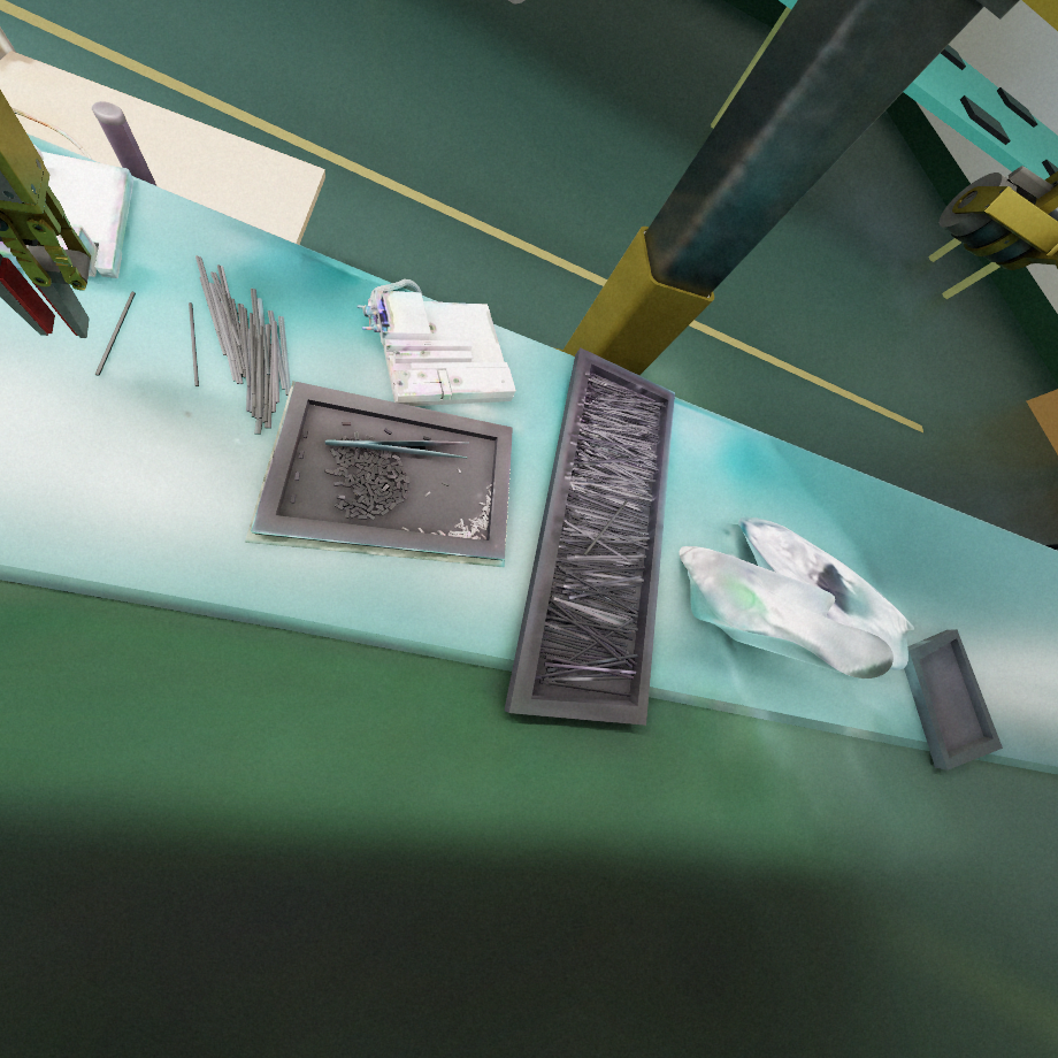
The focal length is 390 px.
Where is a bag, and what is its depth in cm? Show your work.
Pixel: (742, 603)
Edge pixels: (770, 650), (796, 579)
Span in pixels = sqrt((796 - 770)**2 + (650 - 579)**2) = 76 px
Real span ~ 9.3 cm
Distance from the camera = focal length * real span / span in pixels = 390 * 9.3 / 76 = 47.7 cm
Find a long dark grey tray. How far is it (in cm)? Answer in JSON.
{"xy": [543, 699], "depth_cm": 40.6}
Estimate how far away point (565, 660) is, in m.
0.434
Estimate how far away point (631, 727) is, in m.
0.448
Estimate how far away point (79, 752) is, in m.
0.303
